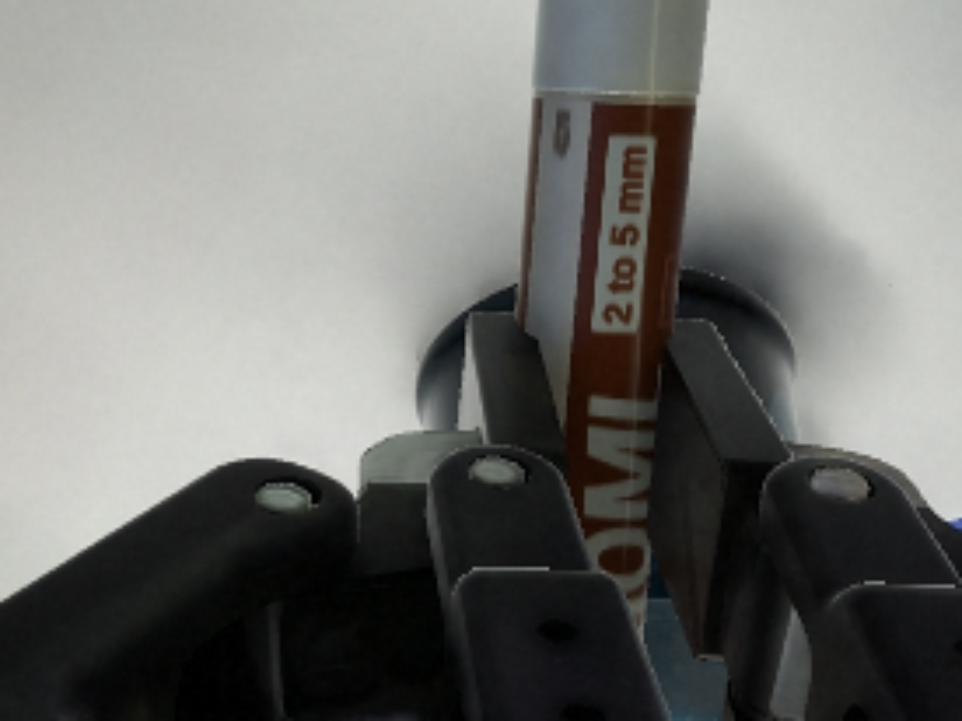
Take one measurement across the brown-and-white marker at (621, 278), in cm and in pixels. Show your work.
Real size: about 1.7 cm
Edge pixels: (518, 267), (678, 284)
Size in the image = sqrt((678 - 518)^2 + (284 - 267)^2) = 161 px
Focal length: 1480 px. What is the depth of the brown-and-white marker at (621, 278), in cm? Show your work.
Depth = focal length * real size / size in the image = 1480 * 1.7 / 161 = 15.6 cm
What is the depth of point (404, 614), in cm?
12.3
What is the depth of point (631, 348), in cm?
15.7
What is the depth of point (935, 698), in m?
0.092
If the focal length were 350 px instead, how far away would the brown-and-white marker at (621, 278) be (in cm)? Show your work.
Depth = focal length * real size / size in the image = 350 * 1.7 / 161 = 3.7 cm
